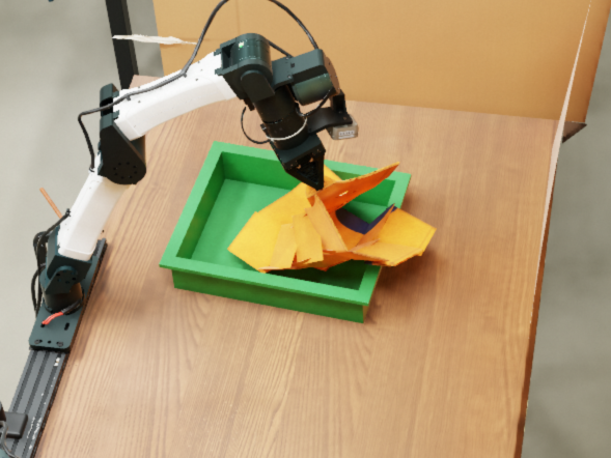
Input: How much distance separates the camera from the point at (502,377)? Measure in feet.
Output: ~8.8 feet
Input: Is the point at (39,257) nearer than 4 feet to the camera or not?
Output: no
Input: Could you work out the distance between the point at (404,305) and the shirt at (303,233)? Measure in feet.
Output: ~0.7 feet
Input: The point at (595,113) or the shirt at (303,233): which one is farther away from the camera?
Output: the point at (595,113)
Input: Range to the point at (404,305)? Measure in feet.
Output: ~9.1 feet
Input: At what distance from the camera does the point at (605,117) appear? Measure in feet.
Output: ~13.4 feet
